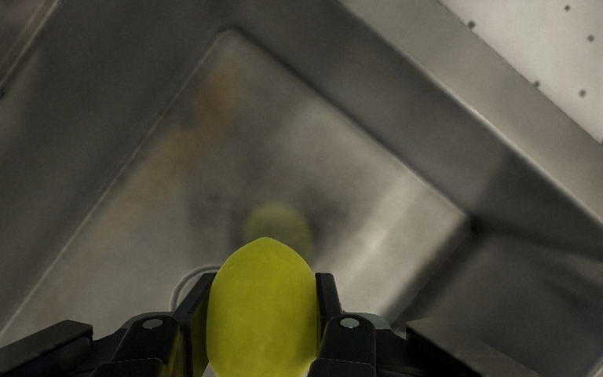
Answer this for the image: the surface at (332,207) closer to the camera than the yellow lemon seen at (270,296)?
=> No
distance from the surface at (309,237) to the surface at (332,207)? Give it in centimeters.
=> Taking depth into account, the surface at (309,237) and the surface at (332,207) are 1.6 cm apart.
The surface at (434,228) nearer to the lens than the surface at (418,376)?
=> No
